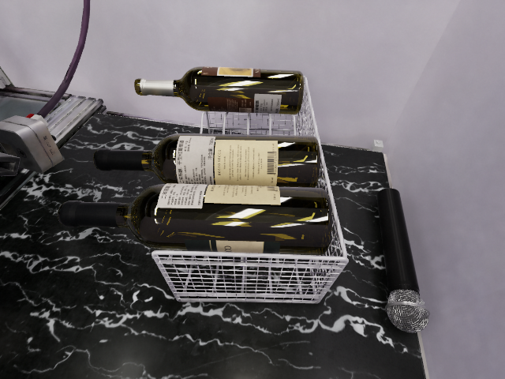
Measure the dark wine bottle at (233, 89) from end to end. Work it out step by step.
Real size ≈ 29.3 cm
Endpoints: (134, 85), (303, 92)
Size in pixels = sqrt((303 - 134)^2 + (92 - 85)^2) = 169 px
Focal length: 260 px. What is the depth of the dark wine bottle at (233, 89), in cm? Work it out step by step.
Depth = focal length * real size / size in pixels = 260 * 29.3 / 169 = 45.1 cm
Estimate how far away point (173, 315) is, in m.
0.365
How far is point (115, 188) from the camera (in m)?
0.507
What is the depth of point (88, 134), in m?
0.607
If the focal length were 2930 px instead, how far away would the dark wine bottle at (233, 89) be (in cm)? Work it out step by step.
Depth = focal length * real size / size in pixels = 2930 * 29.3 / 169 = 508.0 cm
